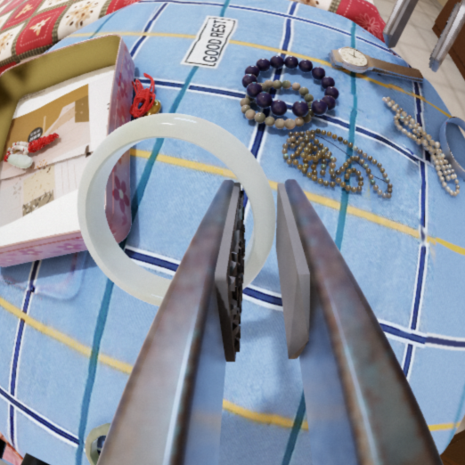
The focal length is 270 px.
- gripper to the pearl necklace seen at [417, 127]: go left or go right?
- Right.
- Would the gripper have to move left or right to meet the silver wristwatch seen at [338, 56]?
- Right.
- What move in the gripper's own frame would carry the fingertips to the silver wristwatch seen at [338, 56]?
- Right: 8.6 cm, up: 9.0 cm, forward: 21.4 cm.
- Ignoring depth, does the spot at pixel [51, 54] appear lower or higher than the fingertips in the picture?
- Higher.
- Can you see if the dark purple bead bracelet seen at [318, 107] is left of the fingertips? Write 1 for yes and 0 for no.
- 0
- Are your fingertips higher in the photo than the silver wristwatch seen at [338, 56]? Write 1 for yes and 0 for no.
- 0.
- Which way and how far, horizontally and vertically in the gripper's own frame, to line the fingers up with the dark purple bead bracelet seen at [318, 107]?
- Right: 5.1 cm, up: 3.3 cm.
